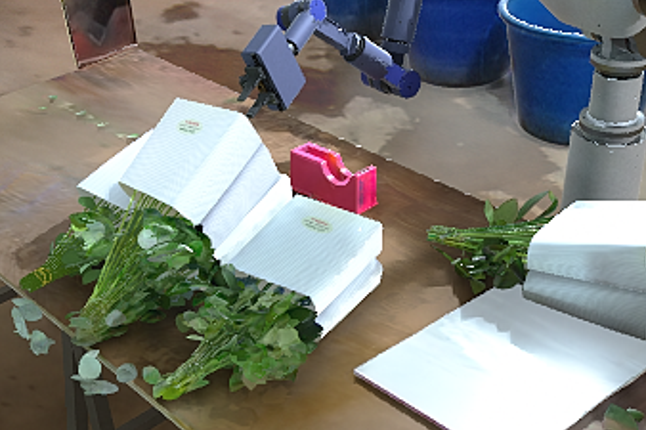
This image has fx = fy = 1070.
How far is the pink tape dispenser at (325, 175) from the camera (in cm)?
237.3
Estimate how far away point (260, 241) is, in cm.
193.4
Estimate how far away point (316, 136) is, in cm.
258.9
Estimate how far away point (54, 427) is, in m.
2.909
